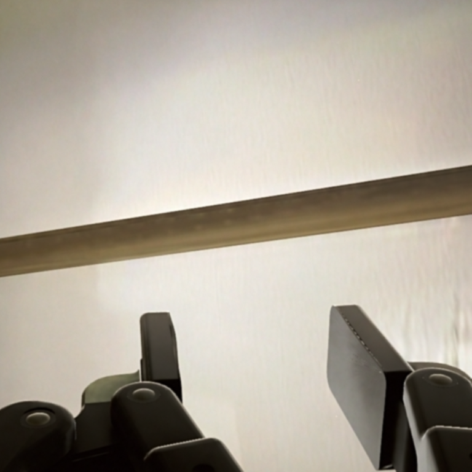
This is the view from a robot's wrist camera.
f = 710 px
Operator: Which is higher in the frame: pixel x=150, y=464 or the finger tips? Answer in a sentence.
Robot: The finger tips are higher in the frame.
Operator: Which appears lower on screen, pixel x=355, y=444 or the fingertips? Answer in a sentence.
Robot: Pixel x=355, y=444 is lower in the picture.
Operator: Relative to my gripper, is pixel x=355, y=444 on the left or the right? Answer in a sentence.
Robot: With the gripper as reference, pixel x=355, y=444 sits to the right.
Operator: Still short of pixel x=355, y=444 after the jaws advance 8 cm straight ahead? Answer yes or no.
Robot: Yes.
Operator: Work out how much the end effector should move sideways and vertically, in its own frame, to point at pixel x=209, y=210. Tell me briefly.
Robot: It's 1.2 cm right and 1.5 cm down.
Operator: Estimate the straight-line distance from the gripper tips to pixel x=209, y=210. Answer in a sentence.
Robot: From the end effector fingertips to pixel x=209, y=210 it is 18.3 cm.
